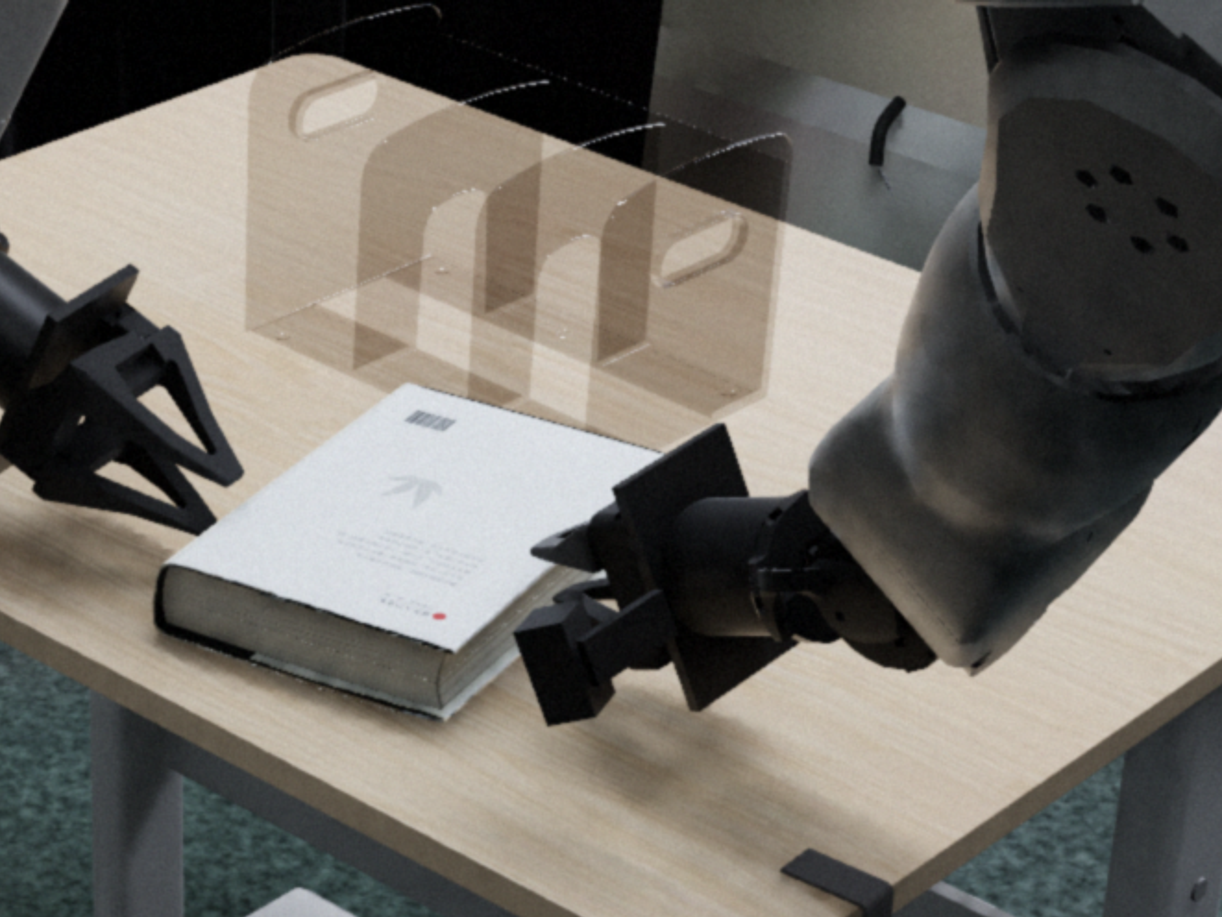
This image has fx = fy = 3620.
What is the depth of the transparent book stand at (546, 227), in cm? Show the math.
True span: about 27.8 cm
Opposite edges: (247, 165), (779, 277)
Apparent span = sqrt((779 - 247)^2 + (277 - 165)^2) = 544 px
Depth = focal length * true span / apparent span = 3620 * 27.8 / 544 = 185.0 cm
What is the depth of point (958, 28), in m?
3.27
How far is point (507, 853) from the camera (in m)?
1.46
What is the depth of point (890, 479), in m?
1.26
